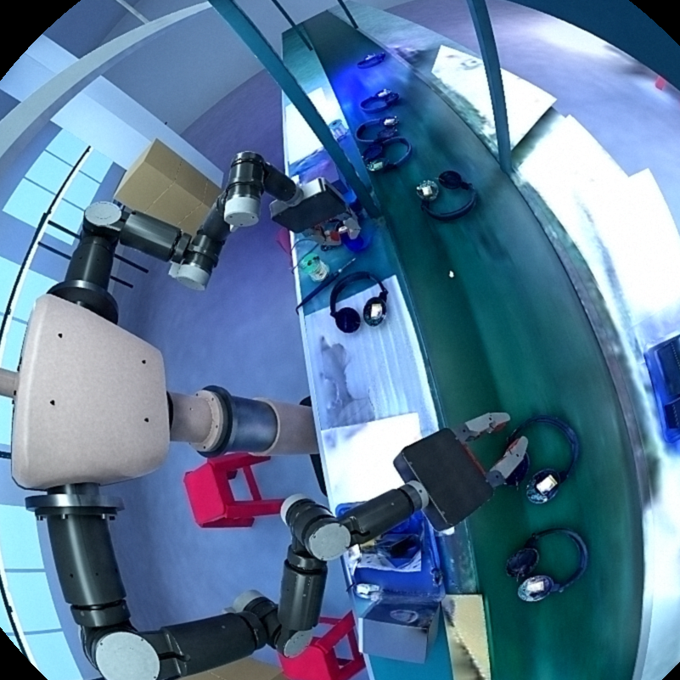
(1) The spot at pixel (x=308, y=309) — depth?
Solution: Its depth is about 930 millimetres.
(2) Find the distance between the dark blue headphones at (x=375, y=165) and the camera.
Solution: Close to 966 millimetres.
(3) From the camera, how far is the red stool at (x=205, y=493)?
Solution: 1329 millimetres or so.
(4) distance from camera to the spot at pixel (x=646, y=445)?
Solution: 401 millimetres, roughly.
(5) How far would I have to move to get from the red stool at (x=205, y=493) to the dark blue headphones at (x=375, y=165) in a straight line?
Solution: Estimated: 1642 millimetres.
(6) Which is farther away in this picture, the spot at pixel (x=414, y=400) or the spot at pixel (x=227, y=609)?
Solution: The spot at pixel (x=414, y=400), I'd say.
